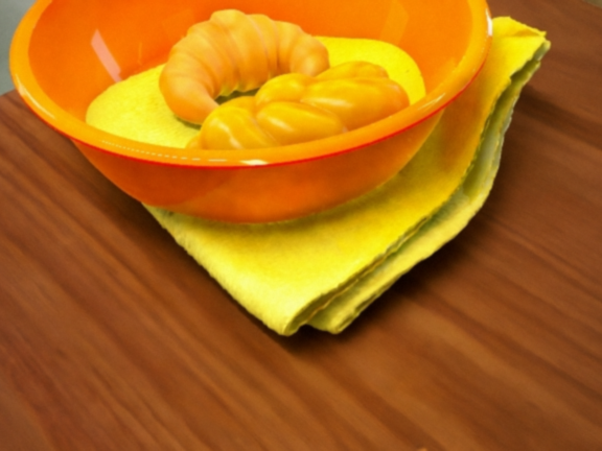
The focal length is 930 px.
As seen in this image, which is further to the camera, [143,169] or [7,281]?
[7,281]

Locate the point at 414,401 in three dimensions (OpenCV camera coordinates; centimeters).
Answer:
(3.1, 4.9, 25.8)

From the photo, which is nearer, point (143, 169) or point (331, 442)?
point (331, 442)

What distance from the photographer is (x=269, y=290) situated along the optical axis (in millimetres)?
268

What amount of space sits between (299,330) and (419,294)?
40 mm

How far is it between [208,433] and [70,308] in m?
0.07

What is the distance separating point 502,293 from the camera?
0.29m

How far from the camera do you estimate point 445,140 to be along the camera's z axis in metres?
0.32

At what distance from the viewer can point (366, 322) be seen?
0.28m

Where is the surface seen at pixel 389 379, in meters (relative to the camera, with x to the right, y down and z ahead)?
(0.025, 0.044, 0.264)

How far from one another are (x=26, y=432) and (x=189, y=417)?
4.5 centimetres

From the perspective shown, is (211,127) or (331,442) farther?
(211,127)

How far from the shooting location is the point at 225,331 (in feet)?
0.92

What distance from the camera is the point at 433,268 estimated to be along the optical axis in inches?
11.68

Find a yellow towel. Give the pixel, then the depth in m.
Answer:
[308, 287], 0.266 m

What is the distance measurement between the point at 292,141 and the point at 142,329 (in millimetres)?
76

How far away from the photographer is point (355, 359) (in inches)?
10.62

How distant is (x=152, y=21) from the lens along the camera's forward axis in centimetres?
37.3
